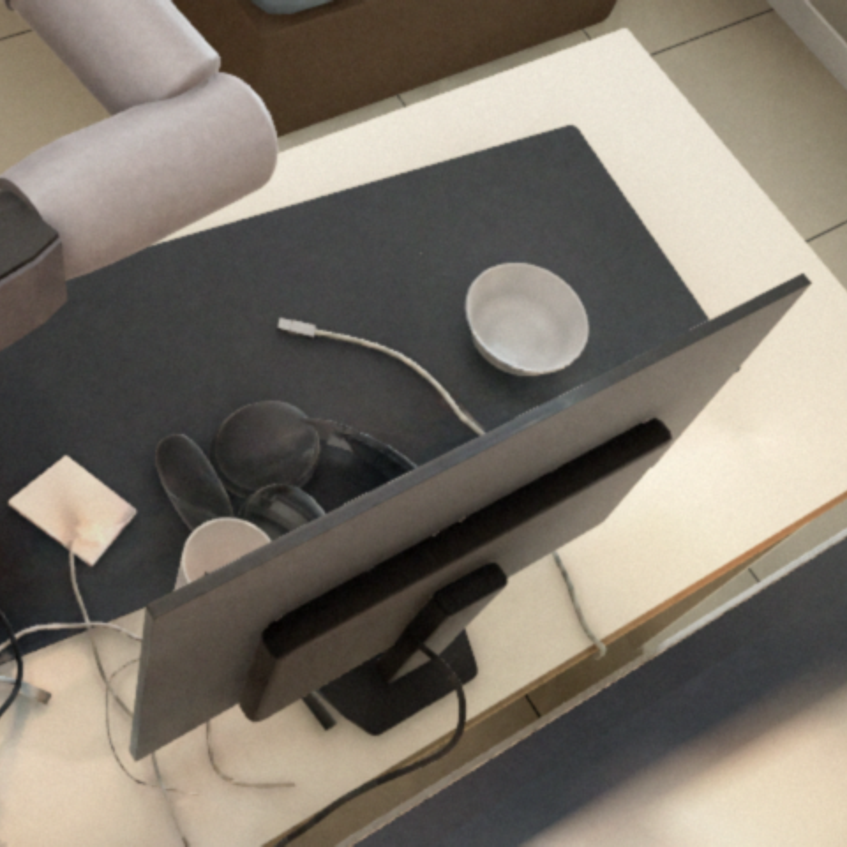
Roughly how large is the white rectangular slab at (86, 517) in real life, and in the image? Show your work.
True size ≈ 8.8 cm
Edges: (35, 478), (114, 539)
Apparent size = √((114 - 35)² + (539 - 478)²) = 100 px
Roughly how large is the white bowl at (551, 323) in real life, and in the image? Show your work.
True size ≈ 12.4 cm
Edges: (465, 319), (587, 319)
Apparent size = 587 - 465 = 122 px
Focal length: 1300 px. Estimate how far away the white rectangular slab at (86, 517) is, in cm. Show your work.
Depth = focal length · true size / apparent size = 1300 · 8.8 / 100 = 114.4 cm
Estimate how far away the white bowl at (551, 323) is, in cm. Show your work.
Depth = focal length · true size / apparent size = 1300 · 12.4 / 122 = 132.1 cm
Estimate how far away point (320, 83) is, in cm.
227.5
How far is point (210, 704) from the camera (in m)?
0.98
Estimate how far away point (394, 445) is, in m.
1.23
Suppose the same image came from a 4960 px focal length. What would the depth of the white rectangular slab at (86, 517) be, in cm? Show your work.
Depth = focal length · true size / apparent size = 4960 · 8.8 / 100 = 436.5 cm
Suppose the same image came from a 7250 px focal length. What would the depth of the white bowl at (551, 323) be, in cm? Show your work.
Depth = focal length · true size / apparent size = 7250 · 12.4 / 122 = 736.9 cm
